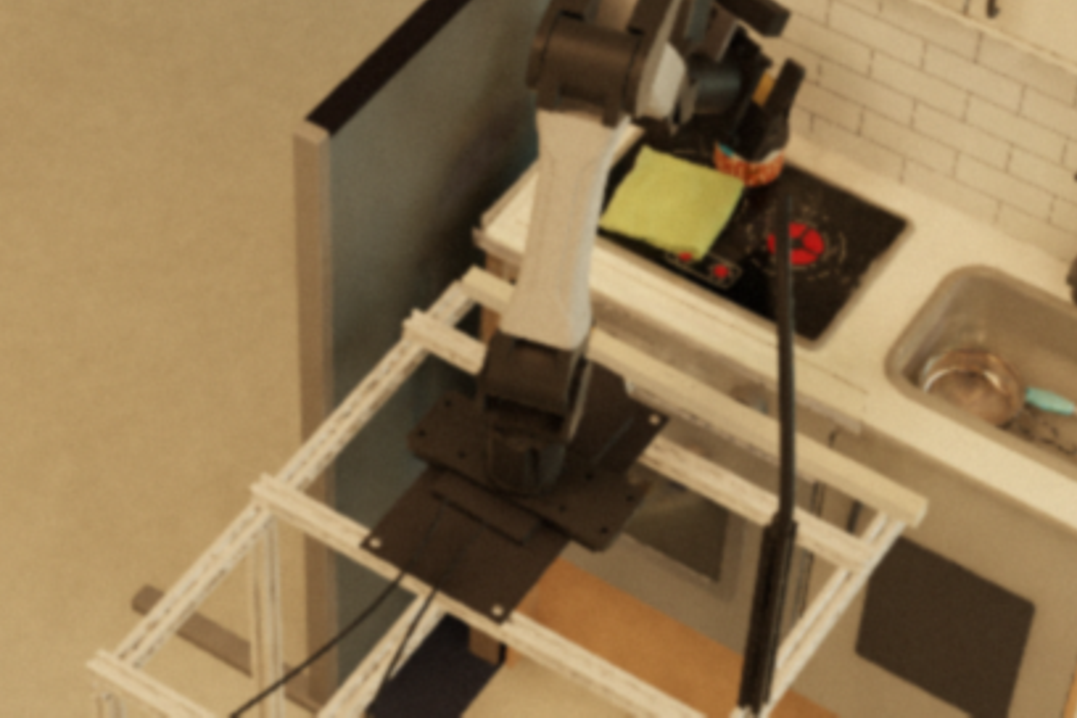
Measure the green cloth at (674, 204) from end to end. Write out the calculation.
Physical size ~ 10.9 cm
Edge pixels: (618, 185), (725, 222)
Size in the image = sqrt((725 - 618)**2 + (222 - 185)**2) = 113 px
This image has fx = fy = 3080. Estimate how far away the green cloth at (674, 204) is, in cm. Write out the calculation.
Distance from the camera = focal length * physical size / size in the image = 3080 * 10.9 / 113 = 297.1 cm
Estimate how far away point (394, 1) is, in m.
4.04
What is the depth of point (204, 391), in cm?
357.1
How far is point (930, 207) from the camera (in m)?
2.88
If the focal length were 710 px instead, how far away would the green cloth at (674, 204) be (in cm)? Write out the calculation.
Distance from the camera = focal length * physical size / size in the image = 710 * 10.9 / 113 = 68.5 cm
